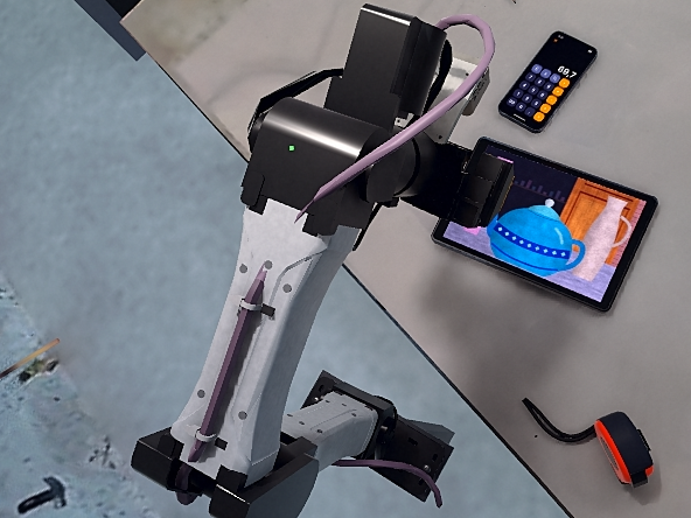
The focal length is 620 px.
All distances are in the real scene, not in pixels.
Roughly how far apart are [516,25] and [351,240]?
0.692 meters

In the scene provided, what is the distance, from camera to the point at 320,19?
1.044 metres

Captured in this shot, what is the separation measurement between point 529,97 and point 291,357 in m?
0.652

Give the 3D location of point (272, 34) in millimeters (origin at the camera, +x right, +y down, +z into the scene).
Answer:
(-121, -373, 1060)

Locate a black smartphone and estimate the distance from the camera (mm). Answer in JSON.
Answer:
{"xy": [544, 91], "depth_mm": 896}

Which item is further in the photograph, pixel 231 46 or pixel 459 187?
pixel 231 46

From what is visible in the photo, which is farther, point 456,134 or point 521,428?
point 456,134

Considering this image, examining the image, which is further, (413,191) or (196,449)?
(413,191)

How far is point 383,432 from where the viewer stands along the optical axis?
0.699m

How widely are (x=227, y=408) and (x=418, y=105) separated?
0.242 meters

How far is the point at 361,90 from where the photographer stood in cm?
41.6

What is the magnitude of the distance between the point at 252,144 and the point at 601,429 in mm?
543

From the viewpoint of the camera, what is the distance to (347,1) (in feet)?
3.410

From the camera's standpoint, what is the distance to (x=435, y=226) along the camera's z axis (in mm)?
878

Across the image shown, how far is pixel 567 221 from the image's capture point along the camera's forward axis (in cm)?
83.2

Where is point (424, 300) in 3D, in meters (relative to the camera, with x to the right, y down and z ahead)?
(0.111, 0.059, 0.869)

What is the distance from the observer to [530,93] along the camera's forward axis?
2.956ft

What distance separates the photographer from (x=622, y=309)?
797 millimetres
